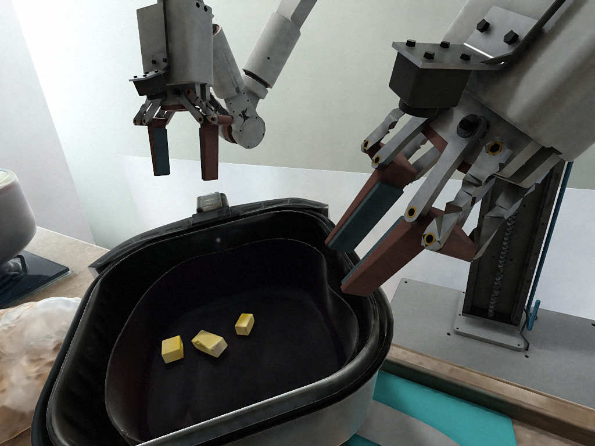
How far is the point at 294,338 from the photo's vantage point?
328 millimetres

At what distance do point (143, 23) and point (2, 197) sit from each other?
0.298 meters

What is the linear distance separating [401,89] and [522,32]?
0.046m

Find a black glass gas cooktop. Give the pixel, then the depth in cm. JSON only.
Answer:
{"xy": [40, 265], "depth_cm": 53.7}

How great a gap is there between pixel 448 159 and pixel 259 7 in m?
1.178

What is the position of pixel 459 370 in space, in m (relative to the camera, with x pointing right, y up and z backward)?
(0.151, -0.138, -0.308)

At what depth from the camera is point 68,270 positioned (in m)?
0.524

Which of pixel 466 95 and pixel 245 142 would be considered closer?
pixel 466 95

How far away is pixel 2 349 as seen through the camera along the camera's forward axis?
315mm

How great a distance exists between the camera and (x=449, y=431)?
0.908ft

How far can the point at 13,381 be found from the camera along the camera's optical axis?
301 millimetres

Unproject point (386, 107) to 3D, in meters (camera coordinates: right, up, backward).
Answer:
(0.281, 0.364, -1.042)

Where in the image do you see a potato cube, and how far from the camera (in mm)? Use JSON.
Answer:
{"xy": [212, 341], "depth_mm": 321}

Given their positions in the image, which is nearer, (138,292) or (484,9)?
(484,9)

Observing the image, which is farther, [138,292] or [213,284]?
[213,284]

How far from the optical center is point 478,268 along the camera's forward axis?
903mm

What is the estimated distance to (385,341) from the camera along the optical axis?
218 millimetres

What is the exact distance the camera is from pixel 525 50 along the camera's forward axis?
0.410 ft

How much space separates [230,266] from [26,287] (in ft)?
1.092
